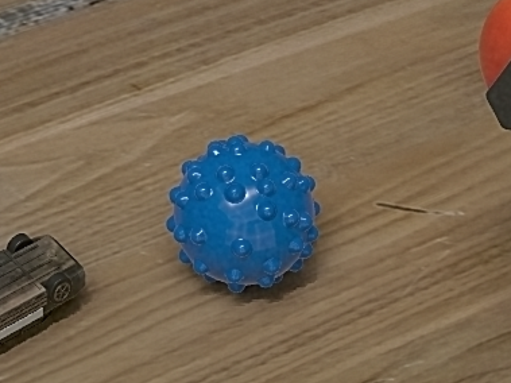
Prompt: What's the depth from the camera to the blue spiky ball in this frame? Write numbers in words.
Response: six hundred eighty millimetres

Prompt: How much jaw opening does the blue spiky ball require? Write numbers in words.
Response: fifty-seven millimetres

